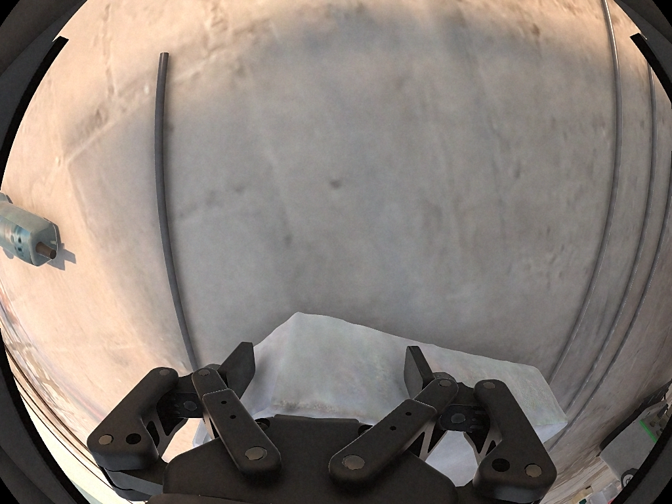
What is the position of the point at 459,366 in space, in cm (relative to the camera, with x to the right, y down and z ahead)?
(8.6, 8.0, 17.0)

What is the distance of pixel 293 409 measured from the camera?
0.110 metres

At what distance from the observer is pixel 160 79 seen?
0.145 m

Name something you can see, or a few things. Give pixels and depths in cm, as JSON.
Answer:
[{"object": "long dark grey strand", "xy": [167, 243], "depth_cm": 19.1}]

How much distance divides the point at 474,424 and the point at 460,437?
5.7 centimetres

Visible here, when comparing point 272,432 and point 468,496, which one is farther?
point 272,432

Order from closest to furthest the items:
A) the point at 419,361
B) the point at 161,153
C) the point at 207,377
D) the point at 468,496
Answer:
the point at 468,496, the point at 207,377, the point at 419,361, the point at 161,153

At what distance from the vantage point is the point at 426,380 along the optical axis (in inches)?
4.17

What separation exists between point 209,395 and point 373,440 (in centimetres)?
5.8

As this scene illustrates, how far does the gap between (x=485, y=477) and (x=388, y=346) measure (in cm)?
11.6

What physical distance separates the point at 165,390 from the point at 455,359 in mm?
179

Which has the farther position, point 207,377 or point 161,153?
point 161,153

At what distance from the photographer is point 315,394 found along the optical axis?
116 mm

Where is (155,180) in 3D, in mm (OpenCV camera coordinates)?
(-134, -53, 173)

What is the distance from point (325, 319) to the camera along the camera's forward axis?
16.8 cm

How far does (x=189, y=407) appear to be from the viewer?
0.097 meters

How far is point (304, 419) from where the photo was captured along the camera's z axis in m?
0.085

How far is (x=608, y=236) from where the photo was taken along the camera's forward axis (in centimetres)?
16.5
